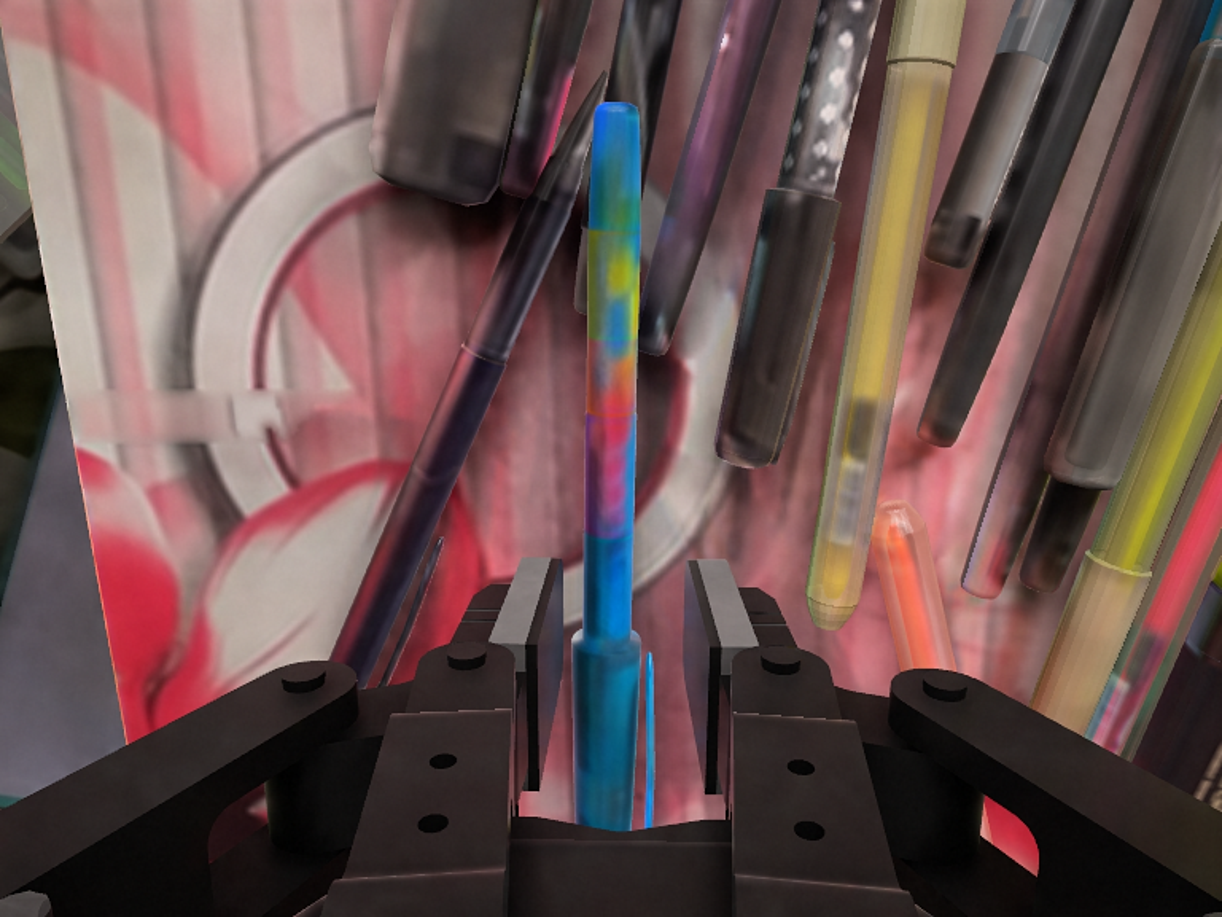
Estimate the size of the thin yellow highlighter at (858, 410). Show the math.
Actual size ≈ 9.9 cm
Endpoints: (820, 626), (922, 56)
Size in the image = sqrt((922 - 820)^2 + (626 - 56)^2) = 579 px
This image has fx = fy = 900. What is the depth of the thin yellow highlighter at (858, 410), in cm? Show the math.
Depth = focal length * actual size / size in the image = 900 * 9.9 / 579 = 15.4 cm
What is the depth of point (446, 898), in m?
0.061
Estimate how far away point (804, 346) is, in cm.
15.7
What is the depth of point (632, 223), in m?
0.145
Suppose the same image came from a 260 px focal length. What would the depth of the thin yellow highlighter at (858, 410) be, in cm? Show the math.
Depth = focal length * actual size / size in the image = 260 * 9.9 / 579 = 4.4 cm
